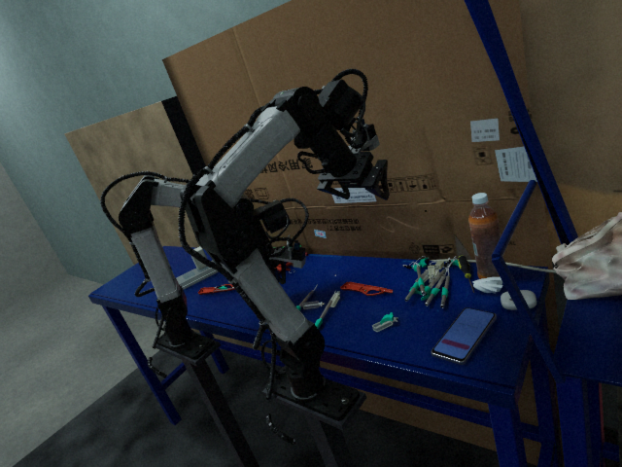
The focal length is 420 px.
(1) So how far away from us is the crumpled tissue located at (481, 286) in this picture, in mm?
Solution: 956
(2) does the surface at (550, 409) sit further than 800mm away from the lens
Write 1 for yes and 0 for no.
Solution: 1
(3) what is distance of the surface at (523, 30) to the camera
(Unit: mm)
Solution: 830
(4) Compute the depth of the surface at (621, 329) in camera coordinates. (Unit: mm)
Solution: 759
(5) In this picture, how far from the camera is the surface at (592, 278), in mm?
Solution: 839
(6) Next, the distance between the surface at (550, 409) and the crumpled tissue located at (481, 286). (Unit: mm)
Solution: 452
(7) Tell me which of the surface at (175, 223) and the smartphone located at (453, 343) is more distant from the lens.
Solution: surface at (175, 223)
